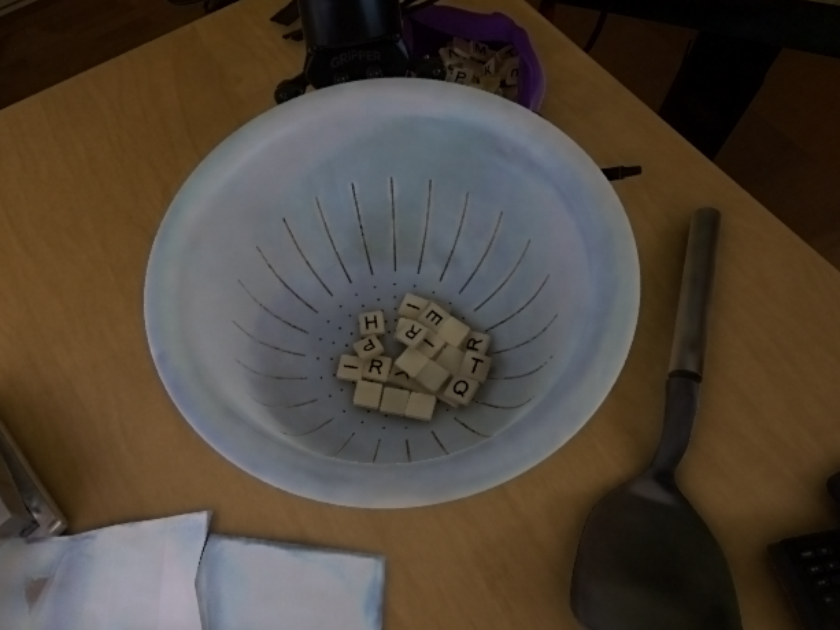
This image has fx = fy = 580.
The estimated width of the white colander bowl is 26.1 centimeters.
